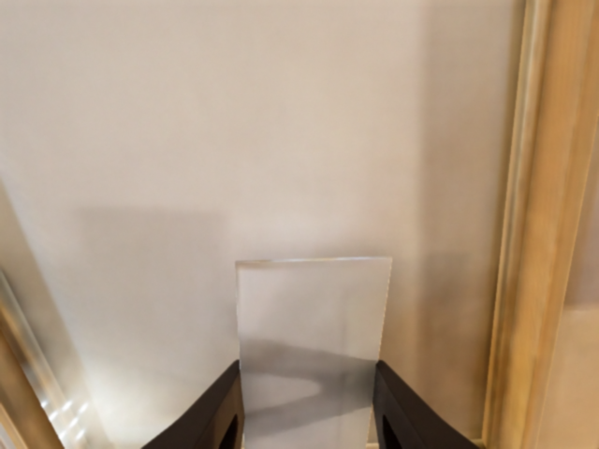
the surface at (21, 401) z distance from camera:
0.133 meters
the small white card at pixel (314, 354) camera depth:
0.094 meters
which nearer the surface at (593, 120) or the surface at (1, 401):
the surface at (593, 120)
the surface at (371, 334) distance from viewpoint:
0.093 meters
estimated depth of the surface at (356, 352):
0.095 meters
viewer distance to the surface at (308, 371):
0.096 meters
